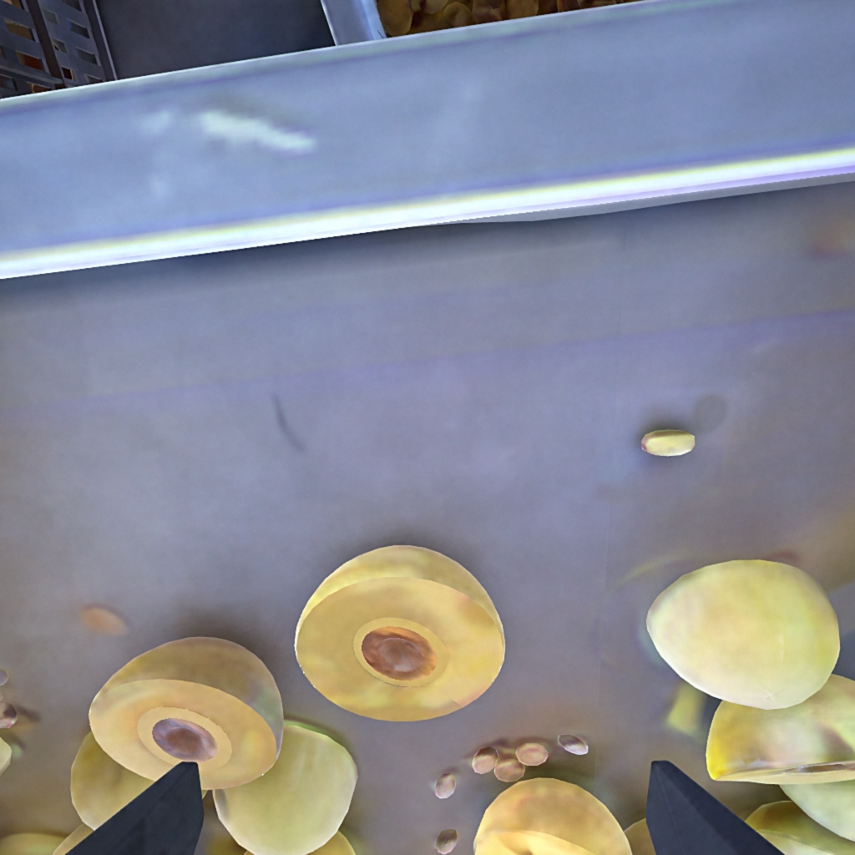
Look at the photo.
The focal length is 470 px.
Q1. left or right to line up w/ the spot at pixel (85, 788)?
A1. Left

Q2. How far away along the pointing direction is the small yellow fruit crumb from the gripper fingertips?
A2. 62 mm

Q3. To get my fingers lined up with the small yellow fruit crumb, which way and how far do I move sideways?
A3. 74 mm right

